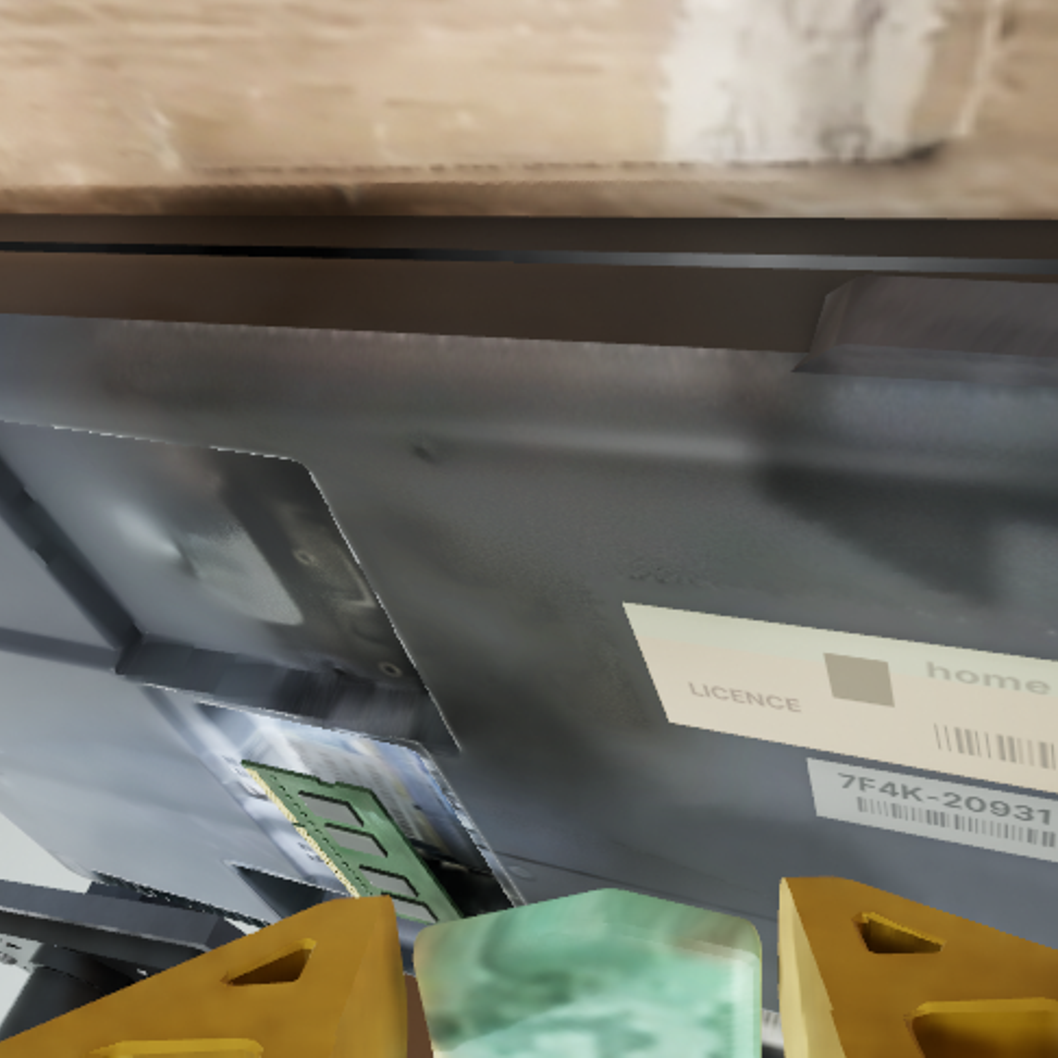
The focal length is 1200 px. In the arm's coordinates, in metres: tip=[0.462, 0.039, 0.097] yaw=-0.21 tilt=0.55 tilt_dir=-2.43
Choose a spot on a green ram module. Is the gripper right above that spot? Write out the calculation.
Green ram module: pixel (351, 843)
Spot straight below the gripper: (739, 466)
Offset right in the picture ≈ -0.071 m
Offset up in the picture ≈ -0.144 m
Picture right, in the arm's axes = (cos(yaw), sin(yaw)) = (cos(-0.21), sin(-0.21)) = (0.978, -0.208)
Picture up, in the arm's axes = (-sin(yaw), cos(yaw)) = (0.208, 0.978)
Move = offset right × picture right + offset up × picture up = -0.071 × (0.978, -0.208) + (-0.144) × (0.208, 0.978) = (-0.099, -0.126) m
Goal = tip + move = (0.462, 0.039) + (-0.099, -0.126) = (0.363, -0.087) m
Distance to move = √((-0.099)² + (-0.126)²) = 0.160 m
Lined up (within 0.02 m)? 0.160 ≥ 0.02, so no
